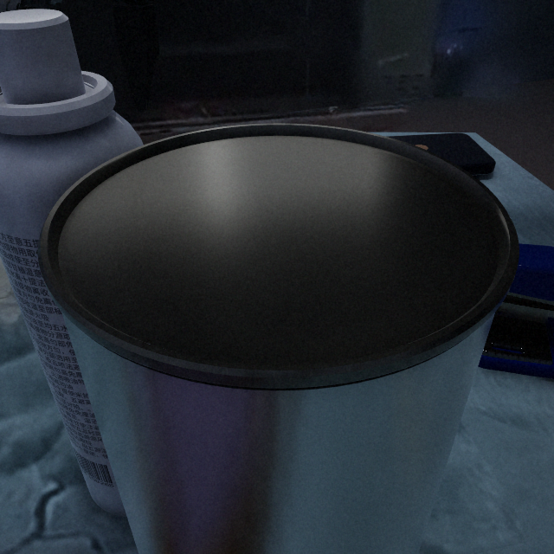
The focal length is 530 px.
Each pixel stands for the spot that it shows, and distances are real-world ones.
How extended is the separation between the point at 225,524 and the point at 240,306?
39 millimetres

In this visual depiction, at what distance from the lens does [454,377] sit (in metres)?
0.081

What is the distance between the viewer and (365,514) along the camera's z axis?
91 millimetres

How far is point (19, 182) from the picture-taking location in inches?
4.82

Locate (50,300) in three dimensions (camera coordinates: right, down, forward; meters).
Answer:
(-0.060, 0.006, 0.141)

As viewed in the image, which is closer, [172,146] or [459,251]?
[459,251]

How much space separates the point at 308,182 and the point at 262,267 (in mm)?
32

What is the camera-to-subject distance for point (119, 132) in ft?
0.438

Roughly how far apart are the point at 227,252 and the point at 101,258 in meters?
0.021

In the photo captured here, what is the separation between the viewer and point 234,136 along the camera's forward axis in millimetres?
130

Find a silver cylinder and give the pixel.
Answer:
(241,339)

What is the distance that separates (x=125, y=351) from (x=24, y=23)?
8.5 centimetres

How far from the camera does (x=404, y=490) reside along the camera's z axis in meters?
0.093

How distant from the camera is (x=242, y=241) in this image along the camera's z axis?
0.093 m

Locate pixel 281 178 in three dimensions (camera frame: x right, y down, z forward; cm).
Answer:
(0.1, -2.1, 11.2)

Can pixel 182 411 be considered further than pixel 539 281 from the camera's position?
No

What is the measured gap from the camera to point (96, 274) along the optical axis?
0.279 ft

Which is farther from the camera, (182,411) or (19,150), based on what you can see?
(19,150)
